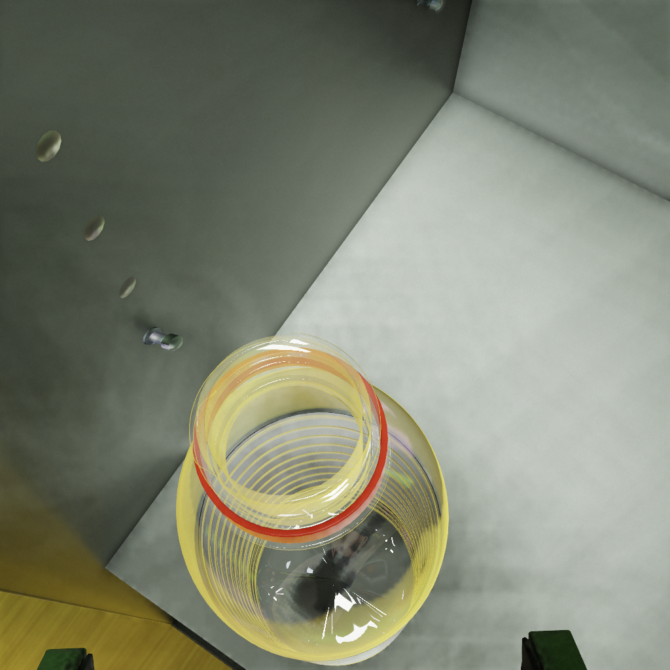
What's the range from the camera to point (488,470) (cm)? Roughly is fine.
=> 34 centimeters
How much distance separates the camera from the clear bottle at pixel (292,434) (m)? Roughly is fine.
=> 0.23 meters
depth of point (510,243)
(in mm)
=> 379 millimeters
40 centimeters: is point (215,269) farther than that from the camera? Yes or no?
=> No
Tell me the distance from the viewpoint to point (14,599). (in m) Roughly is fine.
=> 0.63 meters
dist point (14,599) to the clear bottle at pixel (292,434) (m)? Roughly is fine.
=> 0.50 meters
